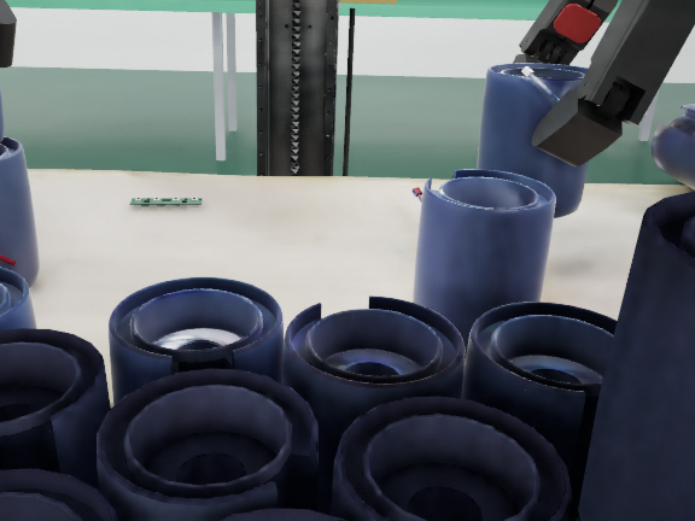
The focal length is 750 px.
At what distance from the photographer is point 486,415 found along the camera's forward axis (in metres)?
0.32

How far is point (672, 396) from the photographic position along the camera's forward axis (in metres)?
0.19

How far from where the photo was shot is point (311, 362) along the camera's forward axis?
14.10 inches

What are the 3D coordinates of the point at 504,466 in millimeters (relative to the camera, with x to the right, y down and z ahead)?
(64, 84, 309)

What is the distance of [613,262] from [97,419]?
517 millimetres

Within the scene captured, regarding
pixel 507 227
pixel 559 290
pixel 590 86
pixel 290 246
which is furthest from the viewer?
pixel 290 246

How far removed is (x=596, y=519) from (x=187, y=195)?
2.139 feet

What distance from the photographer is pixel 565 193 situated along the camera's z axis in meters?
0.61

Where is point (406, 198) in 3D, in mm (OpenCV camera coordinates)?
(64, -68, 832)

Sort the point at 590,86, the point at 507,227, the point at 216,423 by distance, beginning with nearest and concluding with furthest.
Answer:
the point at 216,423
the point at 507,227
the point at 590,86

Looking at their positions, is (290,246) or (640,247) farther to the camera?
(290,246)

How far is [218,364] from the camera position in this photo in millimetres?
360

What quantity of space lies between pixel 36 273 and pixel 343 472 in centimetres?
41.2

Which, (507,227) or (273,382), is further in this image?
(507,227)

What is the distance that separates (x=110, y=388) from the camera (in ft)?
1.57

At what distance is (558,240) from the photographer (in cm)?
73.8

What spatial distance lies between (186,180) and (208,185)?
3.1 cm

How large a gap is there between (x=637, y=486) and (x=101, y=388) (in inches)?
8.72

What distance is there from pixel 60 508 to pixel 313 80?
1.15 meters

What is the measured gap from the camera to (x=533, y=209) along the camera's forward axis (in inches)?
19.06

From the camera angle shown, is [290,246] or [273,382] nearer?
[273,382]

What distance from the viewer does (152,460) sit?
12.46 inches

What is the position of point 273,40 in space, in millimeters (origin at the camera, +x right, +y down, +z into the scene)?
(-130, -385, 1308)
